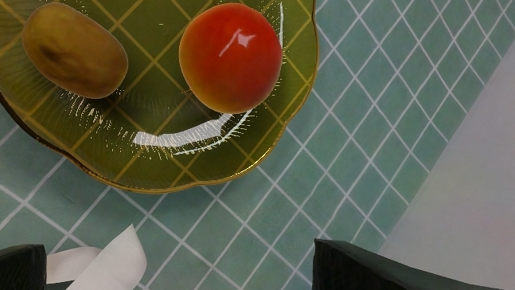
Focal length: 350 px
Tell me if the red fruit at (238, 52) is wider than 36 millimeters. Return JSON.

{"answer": true}

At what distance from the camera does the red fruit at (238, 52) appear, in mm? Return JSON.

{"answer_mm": 219}

